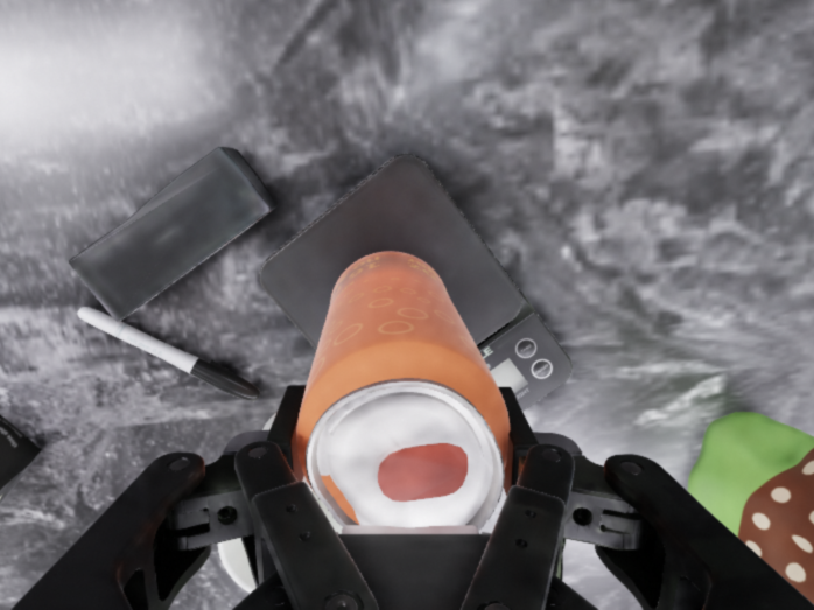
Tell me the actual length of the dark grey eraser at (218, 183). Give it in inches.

About 5.0 in

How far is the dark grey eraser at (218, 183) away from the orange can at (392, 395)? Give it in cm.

About 21.4 cm

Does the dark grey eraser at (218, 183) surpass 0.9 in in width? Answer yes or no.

Yes

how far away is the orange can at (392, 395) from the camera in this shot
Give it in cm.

About 12.9 cm

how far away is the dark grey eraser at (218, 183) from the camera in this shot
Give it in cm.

About 29.8 cm

